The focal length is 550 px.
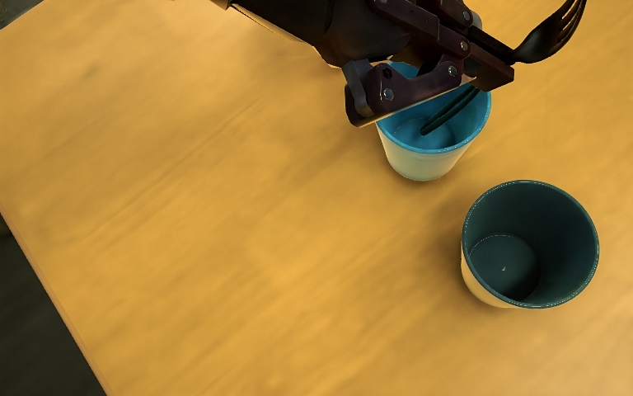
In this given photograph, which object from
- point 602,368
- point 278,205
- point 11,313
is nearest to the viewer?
point 602,368

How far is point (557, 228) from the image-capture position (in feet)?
1.17

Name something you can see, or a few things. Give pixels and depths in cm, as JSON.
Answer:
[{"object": "black fork", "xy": [539, 46], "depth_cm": 28.7}, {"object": "dark teal cup", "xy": [541, 232], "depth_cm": 37.6}]

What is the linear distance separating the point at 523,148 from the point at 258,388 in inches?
10.70

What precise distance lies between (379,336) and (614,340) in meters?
0.16

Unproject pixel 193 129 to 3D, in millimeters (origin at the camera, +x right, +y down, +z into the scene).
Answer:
(-105, -59, 468)

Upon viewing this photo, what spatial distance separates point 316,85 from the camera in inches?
18.45

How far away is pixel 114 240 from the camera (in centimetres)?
44.5

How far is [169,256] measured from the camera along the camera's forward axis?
0.43 m

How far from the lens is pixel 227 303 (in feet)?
1.37

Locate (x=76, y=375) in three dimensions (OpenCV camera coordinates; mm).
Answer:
(-507, 375, 1158)

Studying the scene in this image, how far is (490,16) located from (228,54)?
0.755ft

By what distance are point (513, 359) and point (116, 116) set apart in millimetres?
375

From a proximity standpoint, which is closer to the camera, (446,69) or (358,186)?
(446,69)

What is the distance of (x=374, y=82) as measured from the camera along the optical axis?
0.25 metres

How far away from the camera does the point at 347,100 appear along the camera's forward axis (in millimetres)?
267

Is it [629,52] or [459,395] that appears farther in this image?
[629,52]

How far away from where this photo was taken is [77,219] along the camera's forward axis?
45.4 cm
